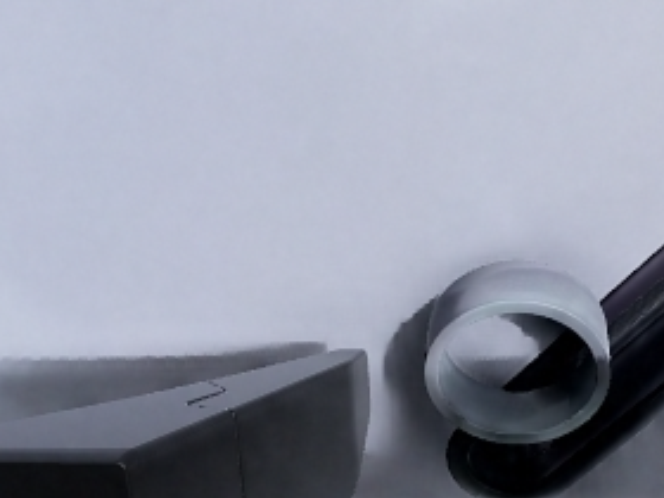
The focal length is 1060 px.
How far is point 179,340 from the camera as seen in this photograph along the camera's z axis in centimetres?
17.0

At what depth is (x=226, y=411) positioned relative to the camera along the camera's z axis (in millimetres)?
99

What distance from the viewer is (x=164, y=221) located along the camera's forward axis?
0.16m

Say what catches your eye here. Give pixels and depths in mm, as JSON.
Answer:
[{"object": "small grey ring", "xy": [463, 409], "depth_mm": 158}]

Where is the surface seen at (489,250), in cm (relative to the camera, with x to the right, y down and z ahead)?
(2.3, 0.0, 15.2)

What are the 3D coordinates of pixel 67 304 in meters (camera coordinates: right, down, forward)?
(-0.039, 0.008, 0.169)

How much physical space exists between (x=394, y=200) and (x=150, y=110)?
0.114 ft

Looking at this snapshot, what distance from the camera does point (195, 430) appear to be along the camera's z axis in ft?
0.30

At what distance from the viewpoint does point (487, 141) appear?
14.2 centimetres

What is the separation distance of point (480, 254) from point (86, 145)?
0.06m

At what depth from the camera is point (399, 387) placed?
0.17 m

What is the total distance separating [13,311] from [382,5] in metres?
0.08

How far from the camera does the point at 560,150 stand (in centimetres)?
14.1

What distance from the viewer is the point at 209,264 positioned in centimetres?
16.1
